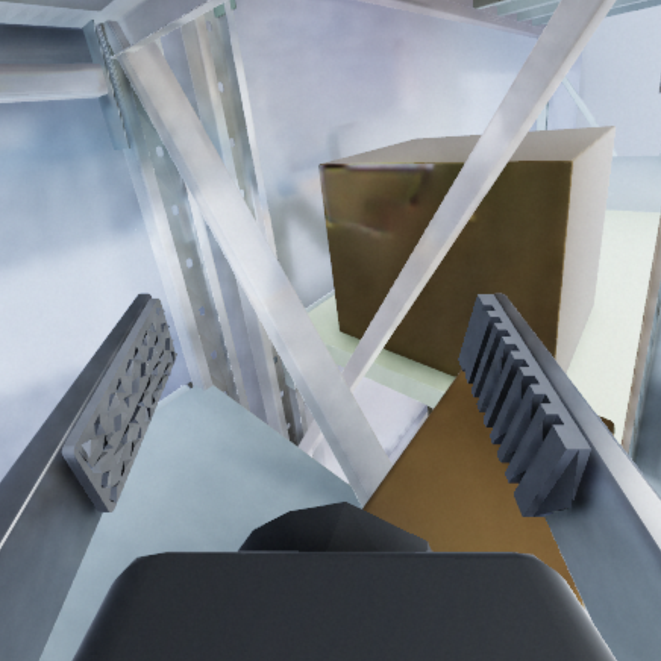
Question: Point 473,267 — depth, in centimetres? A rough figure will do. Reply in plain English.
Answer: The camera is separated from point 473,267 by 32 cm.

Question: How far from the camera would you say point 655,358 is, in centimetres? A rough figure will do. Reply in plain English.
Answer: Along the camera's viewing axis, point 655,358 is 12 cm out.

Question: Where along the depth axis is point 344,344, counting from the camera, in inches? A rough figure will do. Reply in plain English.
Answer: Point 344,344 sits 19 in from the camera.

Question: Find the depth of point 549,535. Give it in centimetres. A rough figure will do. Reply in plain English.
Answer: Point 549,535 appears at a camera distance of 12 cm.

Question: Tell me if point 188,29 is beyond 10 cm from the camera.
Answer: Yes.

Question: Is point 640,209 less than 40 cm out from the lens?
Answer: No.

